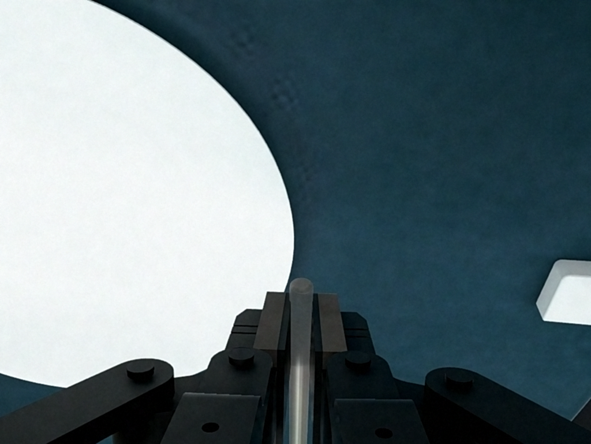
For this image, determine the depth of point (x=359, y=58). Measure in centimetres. approximately 22.1 cm
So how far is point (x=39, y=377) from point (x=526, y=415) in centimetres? approximately 27.7 cm
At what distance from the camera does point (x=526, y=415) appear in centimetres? approximately 9.7 cm
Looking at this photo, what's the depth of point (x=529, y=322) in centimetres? approximately 30.0 cm
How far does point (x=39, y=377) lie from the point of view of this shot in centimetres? approximately 30.8 cm
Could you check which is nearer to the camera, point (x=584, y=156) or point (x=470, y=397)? point (x=470, y=397)
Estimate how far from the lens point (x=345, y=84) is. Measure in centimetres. approximately 22.7 cm
